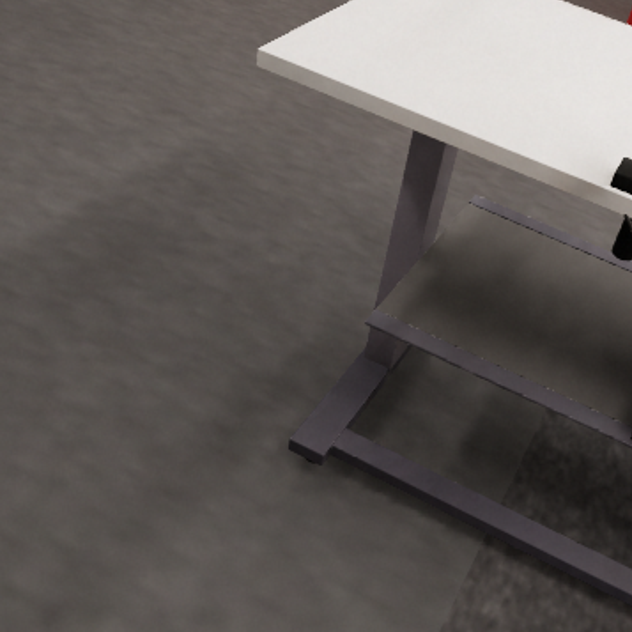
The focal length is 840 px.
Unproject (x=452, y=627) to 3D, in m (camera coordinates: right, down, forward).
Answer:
(0.223, 0.494, 1.342)

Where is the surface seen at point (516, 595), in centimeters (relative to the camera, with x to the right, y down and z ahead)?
(33.9, 46.8, 139.2)

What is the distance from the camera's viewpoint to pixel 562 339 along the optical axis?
1376mm

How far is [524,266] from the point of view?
151.9 centimetres

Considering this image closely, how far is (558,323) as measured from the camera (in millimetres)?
1406

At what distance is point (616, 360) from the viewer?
1350 millimetres

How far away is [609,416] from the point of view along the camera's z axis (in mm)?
1250

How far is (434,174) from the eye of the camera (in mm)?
1371

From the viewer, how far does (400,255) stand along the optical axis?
149.9 cm

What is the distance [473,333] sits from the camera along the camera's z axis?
53.55 inches

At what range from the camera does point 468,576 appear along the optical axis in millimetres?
1413
